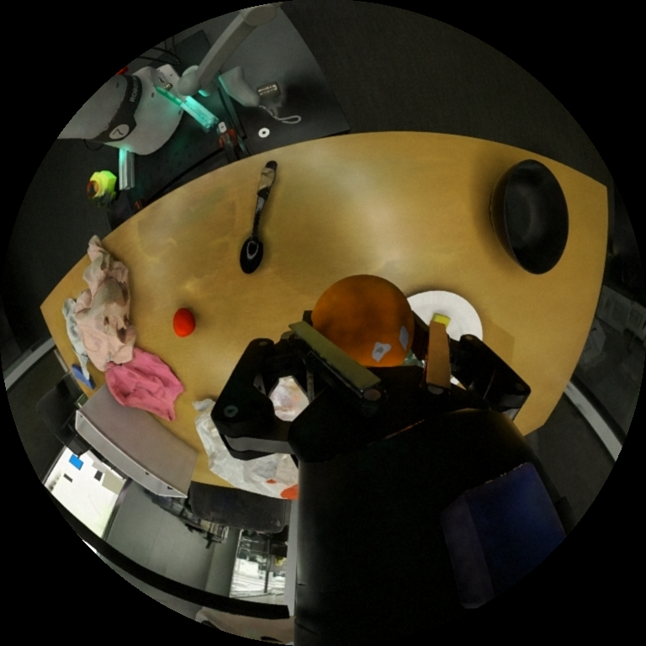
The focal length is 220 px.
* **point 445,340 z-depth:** 9.9 centimetres
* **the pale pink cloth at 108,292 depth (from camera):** 24.3 centimetres
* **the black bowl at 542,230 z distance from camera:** 22.4 centimetres
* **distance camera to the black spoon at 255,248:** 28.2 centimetres
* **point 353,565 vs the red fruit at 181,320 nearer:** Point 353,565
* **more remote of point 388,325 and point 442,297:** Point 442,297
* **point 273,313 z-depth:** 32.7 centimetres
